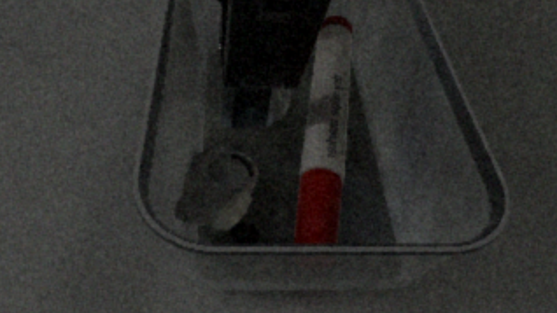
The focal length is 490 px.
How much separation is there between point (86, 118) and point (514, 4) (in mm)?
273

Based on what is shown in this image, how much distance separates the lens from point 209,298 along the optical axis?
0.174m

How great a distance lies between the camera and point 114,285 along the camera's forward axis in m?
0.173

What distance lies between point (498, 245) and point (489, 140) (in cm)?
5.9

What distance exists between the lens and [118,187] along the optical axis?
19.9 cm

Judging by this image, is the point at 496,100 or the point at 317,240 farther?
the point at 496,100

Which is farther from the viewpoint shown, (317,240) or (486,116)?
(486,116)

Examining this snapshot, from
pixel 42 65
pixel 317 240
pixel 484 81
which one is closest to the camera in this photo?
pixel 317 240

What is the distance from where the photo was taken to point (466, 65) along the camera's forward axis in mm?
274

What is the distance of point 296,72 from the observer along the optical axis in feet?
0.507

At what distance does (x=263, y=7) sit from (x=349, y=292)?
10.8 cm

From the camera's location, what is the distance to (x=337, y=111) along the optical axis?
21.0 cm

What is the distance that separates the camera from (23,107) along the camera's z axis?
0.220m

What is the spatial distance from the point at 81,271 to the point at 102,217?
0.073 feet

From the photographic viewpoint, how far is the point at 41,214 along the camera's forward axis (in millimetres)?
188

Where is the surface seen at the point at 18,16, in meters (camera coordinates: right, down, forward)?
(-0.139, -0.075, 0.260)

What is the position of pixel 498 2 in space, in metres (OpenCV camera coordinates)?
(0.144, -0.101, 0.320)

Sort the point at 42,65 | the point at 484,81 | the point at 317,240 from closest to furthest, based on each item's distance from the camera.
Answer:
the point at 317,240 → the point at 42,65 → the point at 484,81

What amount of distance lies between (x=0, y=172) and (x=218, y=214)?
3.66 inches

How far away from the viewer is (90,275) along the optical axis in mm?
175

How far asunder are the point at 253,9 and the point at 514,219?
0.150 metres

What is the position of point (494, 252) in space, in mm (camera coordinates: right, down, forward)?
(85, 38, 199)

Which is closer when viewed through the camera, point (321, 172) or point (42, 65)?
point (321, 172)
